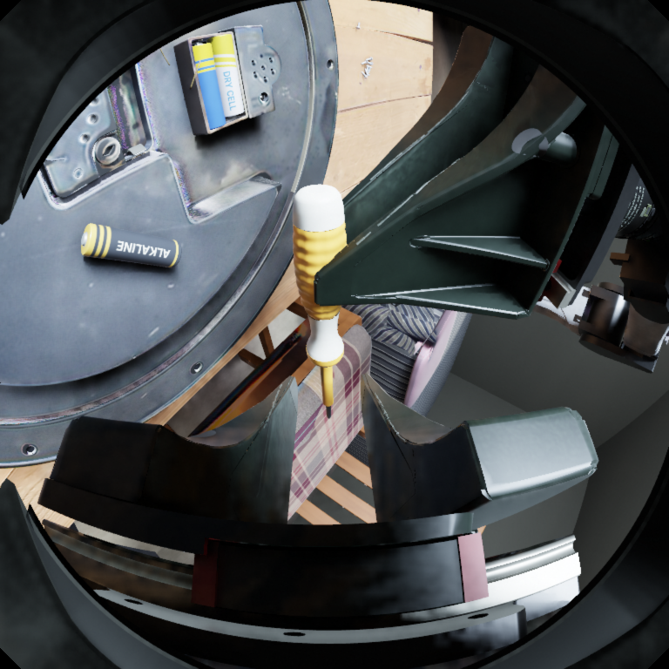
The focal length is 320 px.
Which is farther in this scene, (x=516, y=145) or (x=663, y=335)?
(x=663, y=335)

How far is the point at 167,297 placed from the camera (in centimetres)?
15.5

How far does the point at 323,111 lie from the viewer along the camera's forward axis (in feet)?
0.68

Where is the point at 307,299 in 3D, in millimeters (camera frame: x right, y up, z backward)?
(-9, 12, -107)

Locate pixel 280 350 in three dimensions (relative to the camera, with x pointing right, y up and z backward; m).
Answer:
(-0.088, -0.026, -0.505)

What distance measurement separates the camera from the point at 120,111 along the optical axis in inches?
3.83

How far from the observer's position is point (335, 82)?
0.20 metres

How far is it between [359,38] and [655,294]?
0.35 meters

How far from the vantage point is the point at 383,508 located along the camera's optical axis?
3.70 inches

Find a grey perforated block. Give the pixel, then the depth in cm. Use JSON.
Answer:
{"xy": [249, 55], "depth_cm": 12.0}

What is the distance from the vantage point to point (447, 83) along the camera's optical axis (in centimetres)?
8.8

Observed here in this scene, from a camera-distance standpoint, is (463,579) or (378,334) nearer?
(463,579)

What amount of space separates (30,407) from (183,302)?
114 millimetres

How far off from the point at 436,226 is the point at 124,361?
16.3cm

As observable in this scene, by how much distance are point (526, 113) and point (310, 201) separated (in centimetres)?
6.7

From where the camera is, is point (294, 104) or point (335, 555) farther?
point (294, 104)

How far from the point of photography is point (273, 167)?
19.9cm

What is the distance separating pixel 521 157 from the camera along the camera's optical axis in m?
0.06

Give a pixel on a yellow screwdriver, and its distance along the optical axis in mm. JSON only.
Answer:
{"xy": [308, 245], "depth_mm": 90}
